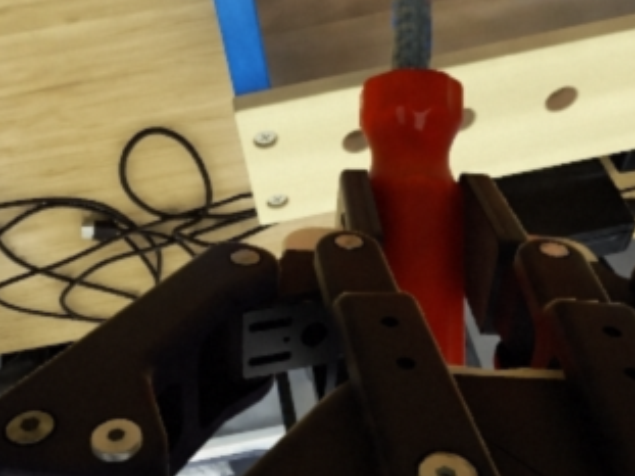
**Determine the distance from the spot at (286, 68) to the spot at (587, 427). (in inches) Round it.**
11 in

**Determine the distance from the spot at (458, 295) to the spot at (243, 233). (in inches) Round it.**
14 in

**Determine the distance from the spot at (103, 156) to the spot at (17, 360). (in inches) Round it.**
10 in

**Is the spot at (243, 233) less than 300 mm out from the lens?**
no

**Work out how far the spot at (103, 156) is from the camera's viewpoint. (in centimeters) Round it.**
42 cm

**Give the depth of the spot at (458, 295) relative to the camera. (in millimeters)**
159 mm

